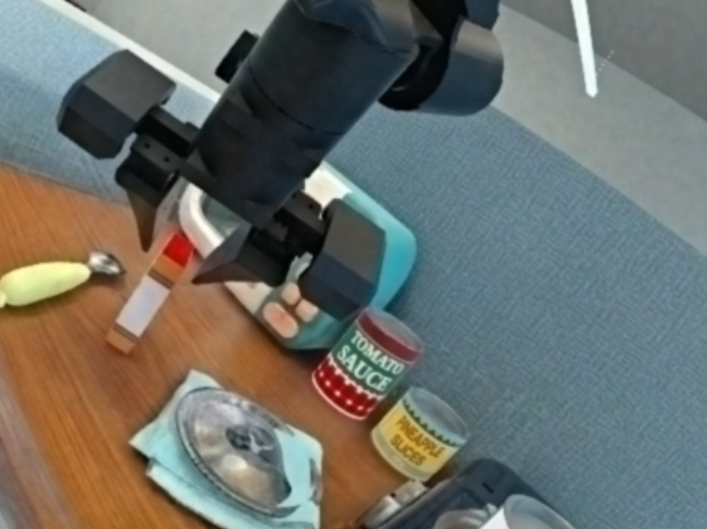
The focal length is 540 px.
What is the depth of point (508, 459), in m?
0.467
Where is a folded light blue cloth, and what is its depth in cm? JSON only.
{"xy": [299, 528], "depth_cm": 24.7}
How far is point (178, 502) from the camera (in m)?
0.233
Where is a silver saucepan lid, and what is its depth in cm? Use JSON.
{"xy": [238, 456], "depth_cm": 27.2}
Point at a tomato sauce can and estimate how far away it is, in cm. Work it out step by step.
Pixel: (353, 372)
Endpoints: (339, 339), (393, 386)
Size in the image = sqrt((393 - 339)^2 + (386 - 339)^2) = 72 px
True size: about 6.3 cm
Depth = focal length * true size / size in the image = 540 * 6.3 / 72 = 47.2 cm
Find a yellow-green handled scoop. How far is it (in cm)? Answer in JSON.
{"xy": [32, 289], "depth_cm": 27.6}
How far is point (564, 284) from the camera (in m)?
0.485
